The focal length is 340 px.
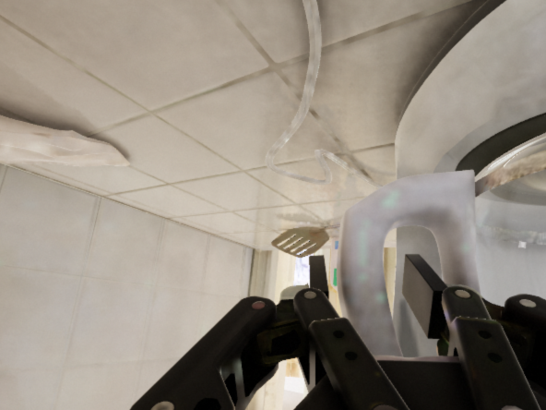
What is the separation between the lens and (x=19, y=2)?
0.180m

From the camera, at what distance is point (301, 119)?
0.211 metres

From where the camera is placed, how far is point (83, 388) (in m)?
0.437

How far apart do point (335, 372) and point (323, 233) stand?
1.538ft

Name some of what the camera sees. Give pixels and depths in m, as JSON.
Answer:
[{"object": "crumpled off-white sheet", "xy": [37, 144], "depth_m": 0.291}, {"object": "slotted turner", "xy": [319, 233], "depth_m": 0.542}]

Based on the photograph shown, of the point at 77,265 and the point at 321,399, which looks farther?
the point at 77,265

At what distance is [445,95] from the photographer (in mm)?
158

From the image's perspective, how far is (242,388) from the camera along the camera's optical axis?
3.99 inches

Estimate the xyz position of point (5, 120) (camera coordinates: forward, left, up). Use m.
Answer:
(0.286, 0.212, 0.066)

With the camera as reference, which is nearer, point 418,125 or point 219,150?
point 418,125

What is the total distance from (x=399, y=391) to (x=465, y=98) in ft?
0.413

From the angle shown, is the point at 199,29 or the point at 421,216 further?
the point at 199,29

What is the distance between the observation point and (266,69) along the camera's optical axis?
0.206 meters

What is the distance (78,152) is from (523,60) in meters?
0.323

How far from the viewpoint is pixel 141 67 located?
0.712 feet

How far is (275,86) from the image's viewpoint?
0.219 m

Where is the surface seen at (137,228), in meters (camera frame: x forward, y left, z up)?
(0.530, 0.205, -0.037)

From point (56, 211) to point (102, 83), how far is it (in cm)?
27.0
